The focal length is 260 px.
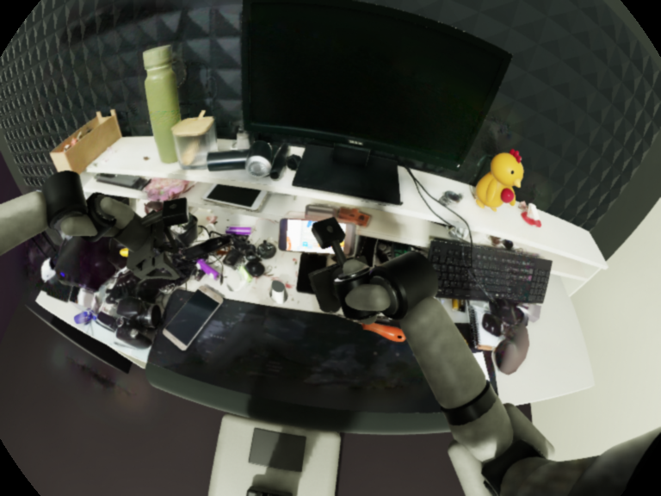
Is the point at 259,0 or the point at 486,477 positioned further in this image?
the point at 259,0

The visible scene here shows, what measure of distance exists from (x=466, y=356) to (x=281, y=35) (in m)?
0.509

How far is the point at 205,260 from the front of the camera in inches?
23.86

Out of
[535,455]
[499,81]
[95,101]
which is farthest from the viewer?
[95,101]

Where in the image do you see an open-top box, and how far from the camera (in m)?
[109,133], 0.529 m

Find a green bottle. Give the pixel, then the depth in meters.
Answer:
[165, 92], 0.391 meters

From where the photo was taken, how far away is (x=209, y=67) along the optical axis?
19.57 inches

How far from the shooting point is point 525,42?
13.72 inches

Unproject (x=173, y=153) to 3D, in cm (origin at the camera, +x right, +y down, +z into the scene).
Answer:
(-35.7, -21.4, 49.8)

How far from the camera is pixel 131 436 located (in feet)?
2.472

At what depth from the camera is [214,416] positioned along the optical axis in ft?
3.077

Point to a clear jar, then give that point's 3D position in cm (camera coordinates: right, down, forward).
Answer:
[190, 149], at (-29.0, -20.4, 46.5)

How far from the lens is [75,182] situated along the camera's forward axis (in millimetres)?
212

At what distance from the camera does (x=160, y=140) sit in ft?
1.522

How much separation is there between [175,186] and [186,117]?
0.734 feet

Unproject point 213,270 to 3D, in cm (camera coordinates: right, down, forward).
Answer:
(-27.4, 5.4, 57.6)

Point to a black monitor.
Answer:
[394, 57]

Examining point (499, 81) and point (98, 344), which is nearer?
point (499, 81)

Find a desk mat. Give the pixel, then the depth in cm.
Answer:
[269,365], 47.6 cm

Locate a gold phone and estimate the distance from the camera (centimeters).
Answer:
[186, 326], 48.5 centimeters

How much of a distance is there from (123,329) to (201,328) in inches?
6.93

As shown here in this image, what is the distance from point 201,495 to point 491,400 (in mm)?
1247

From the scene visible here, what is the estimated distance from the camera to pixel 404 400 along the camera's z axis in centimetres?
46.0
